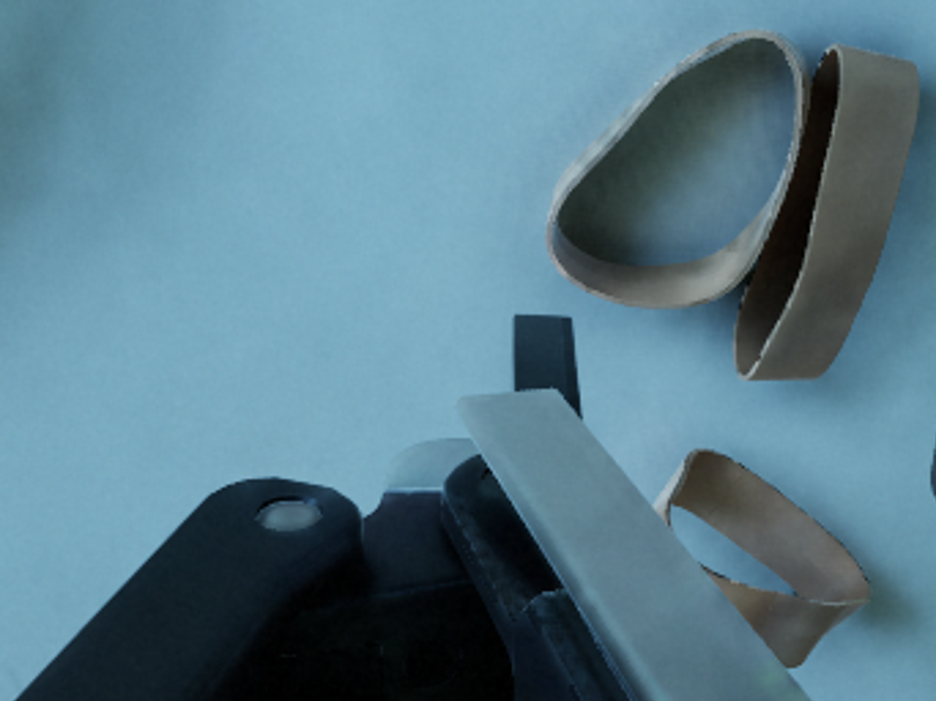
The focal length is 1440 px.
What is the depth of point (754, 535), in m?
0.259
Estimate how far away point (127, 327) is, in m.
0.242
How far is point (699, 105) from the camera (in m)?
0.229
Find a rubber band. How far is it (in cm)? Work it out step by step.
Location: (852, 204)
Endpoints: (777, 380), (883, 54)
Size in pixels = sqrt((883 - 777)^2 + (380 - 54)^2) = 343 px
True size: about 5.4 cm
Distance = focal length * true size / size in pixels = 1440 * 5.4 / 343 = 22.7 cm
